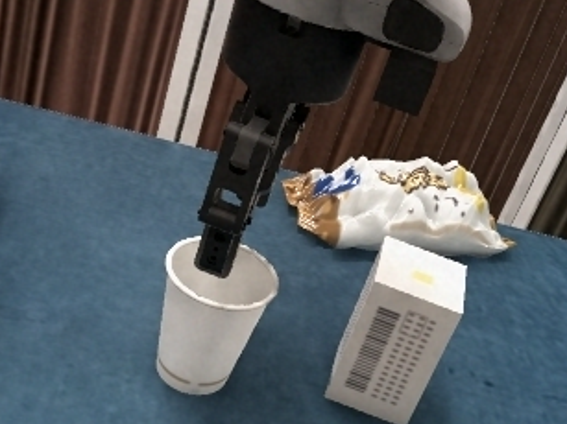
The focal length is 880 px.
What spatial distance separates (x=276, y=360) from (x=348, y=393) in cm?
6.2

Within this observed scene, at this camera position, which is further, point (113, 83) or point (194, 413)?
point (113, 83)

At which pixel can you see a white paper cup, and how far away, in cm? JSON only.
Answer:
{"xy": [202, 347], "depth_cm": 56.8}

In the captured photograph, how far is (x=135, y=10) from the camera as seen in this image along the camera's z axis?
1024 millimetres

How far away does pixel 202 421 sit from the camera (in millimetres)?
579

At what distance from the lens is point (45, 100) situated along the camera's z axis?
1.102 meters

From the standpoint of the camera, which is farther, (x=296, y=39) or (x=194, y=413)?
(x=194, y=413)

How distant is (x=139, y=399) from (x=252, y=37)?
257mm

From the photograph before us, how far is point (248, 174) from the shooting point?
18.01 inches

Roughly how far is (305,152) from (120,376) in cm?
64.4

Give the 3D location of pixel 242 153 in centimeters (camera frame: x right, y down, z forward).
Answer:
(-2.1, -3.0, 45.4)

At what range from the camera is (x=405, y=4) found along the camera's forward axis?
434mm

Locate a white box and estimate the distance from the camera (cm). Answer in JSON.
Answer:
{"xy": [383, 376], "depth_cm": 60.9}

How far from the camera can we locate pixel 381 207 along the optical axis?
2.638 ft

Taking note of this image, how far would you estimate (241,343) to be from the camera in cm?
58.0

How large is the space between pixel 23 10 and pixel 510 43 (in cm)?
63.7

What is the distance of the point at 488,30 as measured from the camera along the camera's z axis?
1.161 m

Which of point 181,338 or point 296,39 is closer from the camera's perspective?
point 296,39

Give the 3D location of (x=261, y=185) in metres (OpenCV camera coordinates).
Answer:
(-0.012, -0.015, 0.491)
